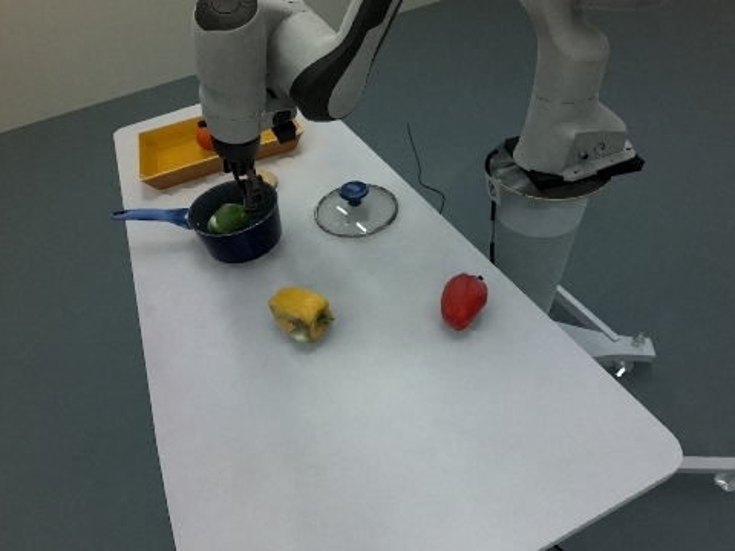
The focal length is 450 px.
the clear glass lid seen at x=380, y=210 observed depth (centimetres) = 88.5
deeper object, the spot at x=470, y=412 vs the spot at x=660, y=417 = spot at x=660, y=417
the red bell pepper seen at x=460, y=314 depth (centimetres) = 65.2
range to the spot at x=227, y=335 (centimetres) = 71.6
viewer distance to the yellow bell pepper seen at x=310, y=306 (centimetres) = 65.7
